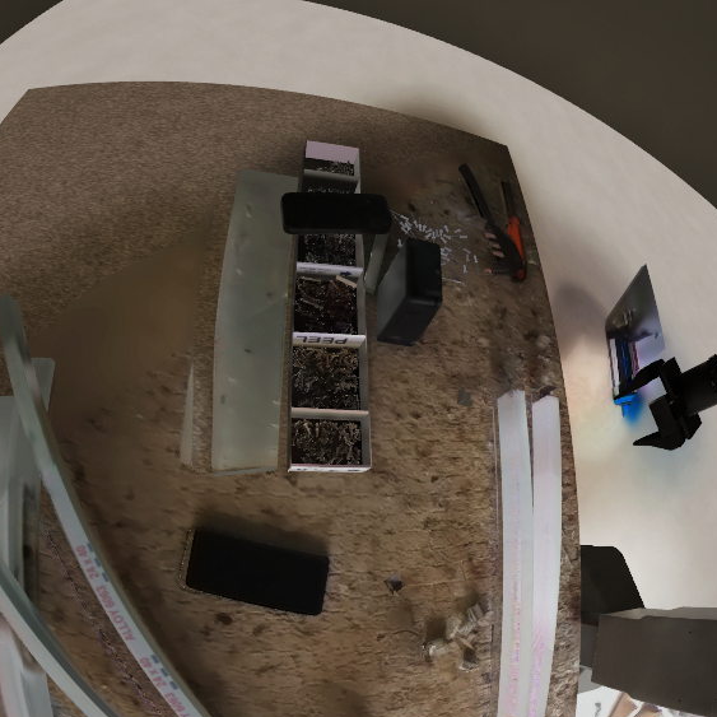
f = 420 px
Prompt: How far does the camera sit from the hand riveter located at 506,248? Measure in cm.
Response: 72.7 centimeters from the camera.

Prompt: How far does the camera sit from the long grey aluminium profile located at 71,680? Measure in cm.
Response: 27.0 centimeters from the camera.

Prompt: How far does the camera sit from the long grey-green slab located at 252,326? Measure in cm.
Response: 52.2 centimeters from the camera.

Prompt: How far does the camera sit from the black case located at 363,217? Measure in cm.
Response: 60.7 centimeters from the camera.

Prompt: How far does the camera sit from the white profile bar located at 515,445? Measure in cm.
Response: 55.3 centimeters from the camera.

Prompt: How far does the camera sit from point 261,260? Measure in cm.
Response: 56.1 centimeters from the camera.

